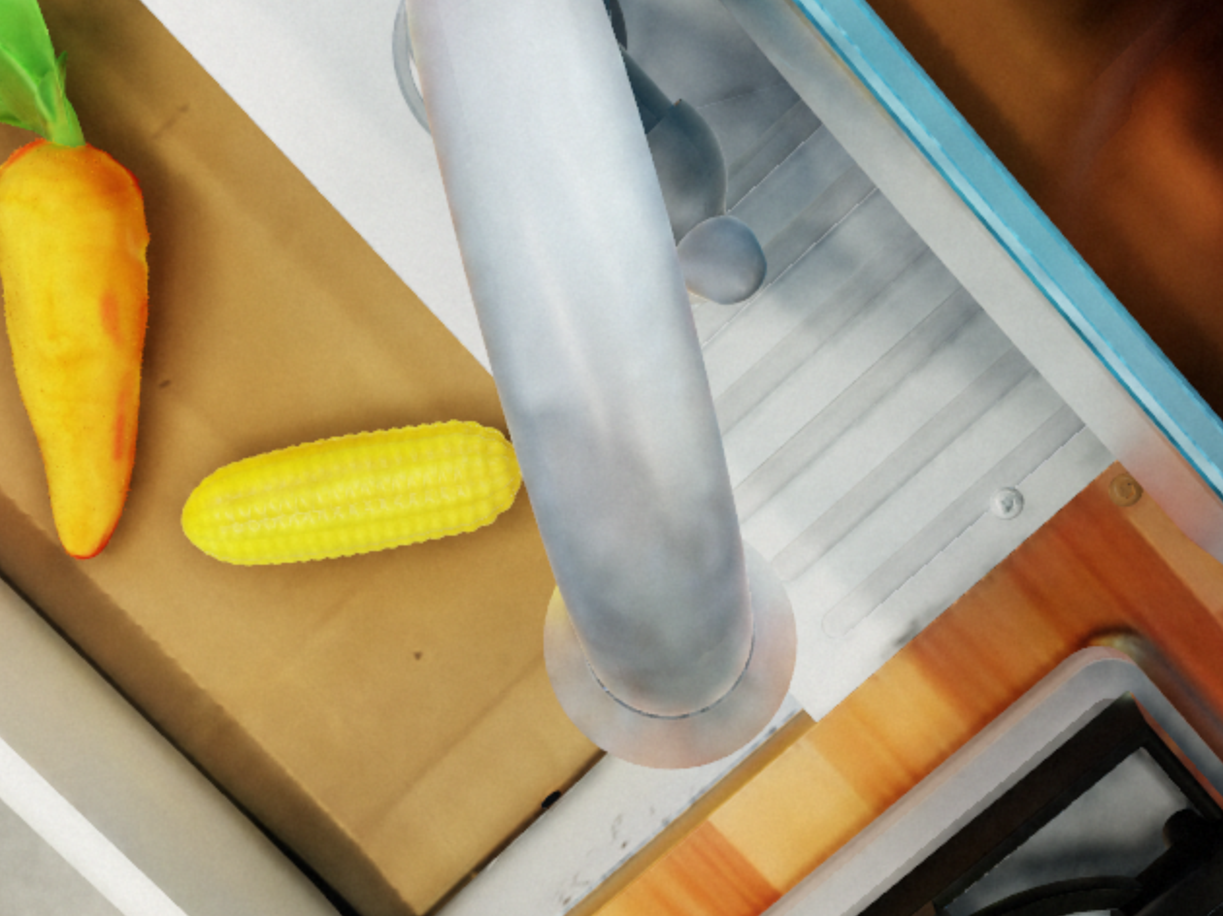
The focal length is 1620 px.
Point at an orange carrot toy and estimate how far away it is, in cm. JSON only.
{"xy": [63, 340], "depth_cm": 41.4}
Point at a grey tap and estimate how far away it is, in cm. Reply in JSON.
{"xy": [583, 259], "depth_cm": 14.4}
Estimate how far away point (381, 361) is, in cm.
45.6
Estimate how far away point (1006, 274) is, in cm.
24.9
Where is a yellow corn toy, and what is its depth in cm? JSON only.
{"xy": [294, 503], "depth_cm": 42.8}
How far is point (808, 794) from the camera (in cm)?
38.5
